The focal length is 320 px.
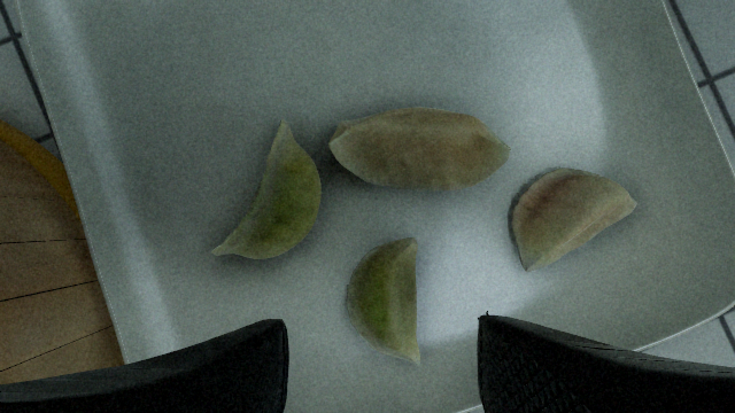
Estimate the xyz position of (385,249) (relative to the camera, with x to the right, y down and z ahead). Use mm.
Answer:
(7, 18, 132)

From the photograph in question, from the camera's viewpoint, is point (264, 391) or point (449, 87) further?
point (449, 87)

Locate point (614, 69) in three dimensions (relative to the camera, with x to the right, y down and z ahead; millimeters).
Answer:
(103, -57, 133)

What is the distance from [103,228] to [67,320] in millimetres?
35

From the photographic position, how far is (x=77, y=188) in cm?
12.2

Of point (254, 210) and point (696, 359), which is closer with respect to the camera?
point (254, 210)

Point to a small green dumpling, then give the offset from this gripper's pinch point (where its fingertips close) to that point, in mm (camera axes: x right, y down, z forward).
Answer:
(383, 303), offset (2, -3, 33)

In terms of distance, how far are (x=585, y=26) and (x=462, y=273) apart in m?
0.116

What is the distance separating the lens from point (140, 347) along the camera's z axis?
120mm

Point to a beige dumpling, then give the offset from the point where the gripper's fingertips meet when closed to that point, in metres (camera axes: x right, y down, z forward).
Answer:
(548, 234), offset (0.064, -0.028, 0.035)

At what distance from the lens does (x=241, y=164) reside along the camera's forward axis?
13.6 cm

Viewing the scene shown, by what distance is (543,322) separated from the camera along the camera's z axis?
13.0 cm

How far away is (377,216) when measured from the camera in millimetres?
135

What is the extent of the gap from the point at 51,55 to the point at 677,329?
0.253 m

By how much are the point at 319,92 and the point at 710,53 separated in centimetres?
17.3

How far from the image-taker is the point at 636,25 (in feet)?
0.419

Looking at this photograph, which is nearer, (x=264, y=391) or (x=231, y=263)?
(x=264, y=391)

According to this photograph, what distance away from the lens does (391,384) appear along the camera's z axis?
12.9cm

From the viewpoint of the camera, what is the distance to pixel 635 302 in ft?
0.403
